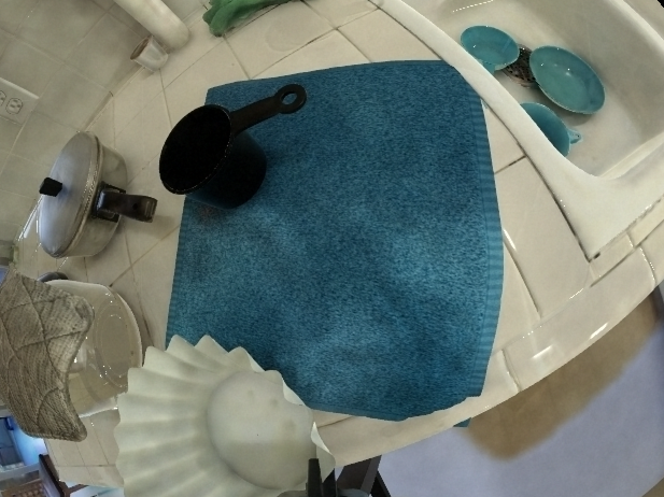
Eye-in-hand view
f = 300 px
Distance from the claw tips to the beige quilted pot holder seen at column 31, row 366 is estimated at 21.7 cm.
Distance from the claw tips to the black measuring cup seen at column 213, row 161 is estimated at 27.1 cm.
